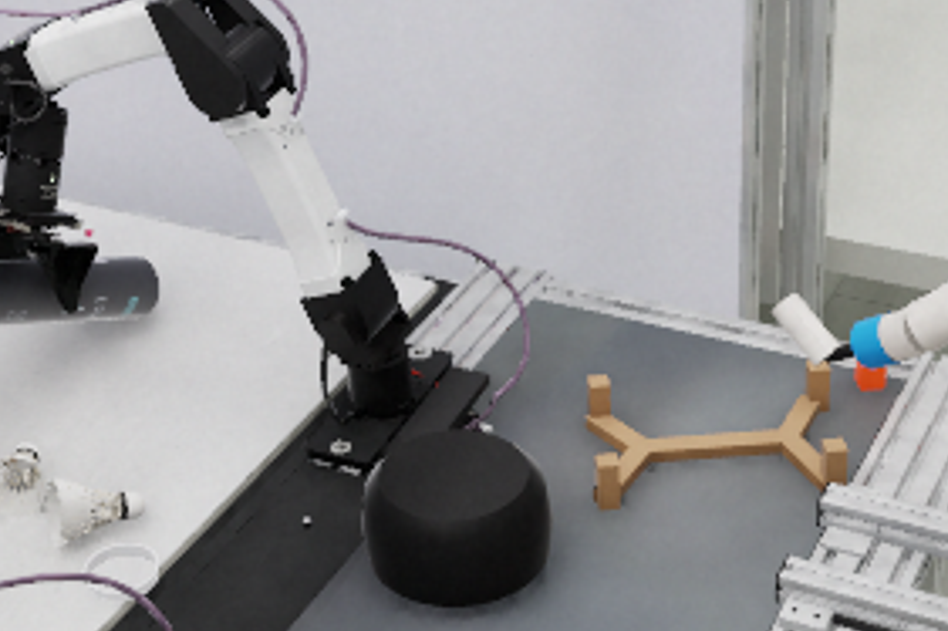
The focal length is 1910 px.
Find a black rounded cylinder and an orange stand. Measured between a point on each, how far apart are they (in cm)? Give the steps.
Black rounded cylinder: at (420, 517), depth ~ 163.1 cm
Orange stand: at (757, 443), depth ~ 180.9 cm
Offset in the image plane ~ 32.5 cm
Depth offset = 180.9 - 163.1 = 17.8 cm
Distance = sqrt(offset in the image plane**2 + depth offset**2) = sqrt(32.5**2 + 17.8**2) = 37.1 cm
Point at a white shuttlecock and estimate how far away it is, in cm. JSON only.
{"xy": [11, 504], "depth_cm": 183.6}
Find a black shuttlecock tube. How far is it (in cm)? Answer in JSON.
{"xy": [32, 298], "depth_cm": 193.6}
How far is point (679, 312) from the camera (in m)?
2.04
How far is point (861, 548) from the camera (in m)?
1.68
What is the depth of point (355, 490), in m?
1.81
